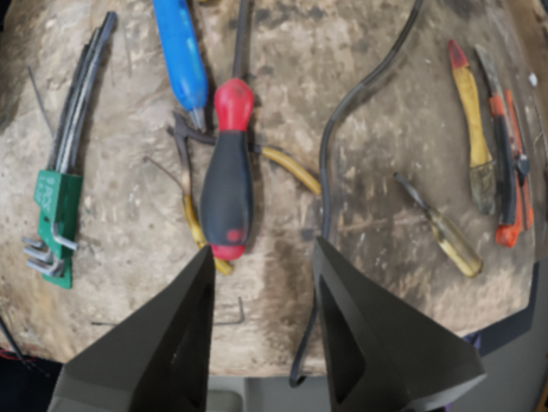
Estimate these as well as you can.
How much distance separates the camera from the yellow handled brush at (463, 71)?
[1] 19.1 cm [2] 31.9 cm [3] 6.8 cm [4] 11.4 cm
[1]
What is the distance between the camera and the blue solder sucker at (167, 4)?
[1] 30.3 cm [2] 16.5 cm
[2]
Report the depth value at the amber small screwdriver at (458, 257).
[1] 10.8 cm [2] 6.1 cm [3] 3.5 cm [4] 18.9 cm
[4]
